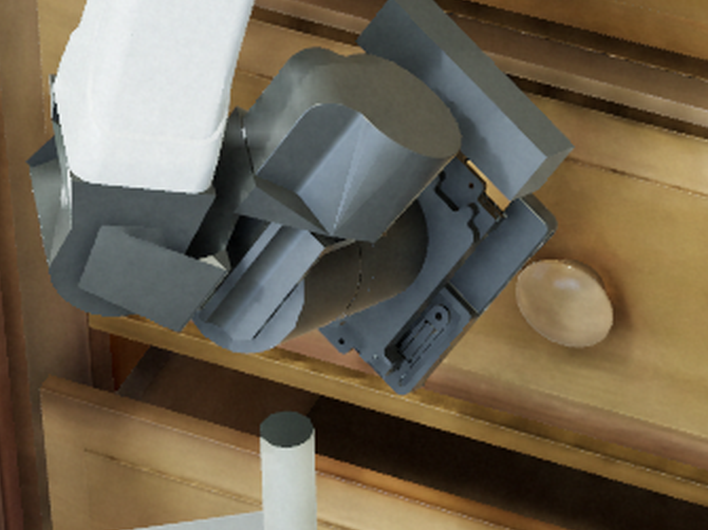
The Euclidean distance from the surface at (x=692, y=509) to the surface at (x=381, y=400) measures 0.27 metres.
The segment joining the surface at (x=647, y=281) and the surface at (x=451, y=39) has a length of 0.27 metres.
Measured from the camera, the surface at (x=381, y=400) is 2.69 metres away.
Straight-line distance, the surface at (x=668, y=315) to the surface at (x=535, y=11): 0.15 metres.
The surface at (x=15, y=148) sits 2.69 metres from the camera.
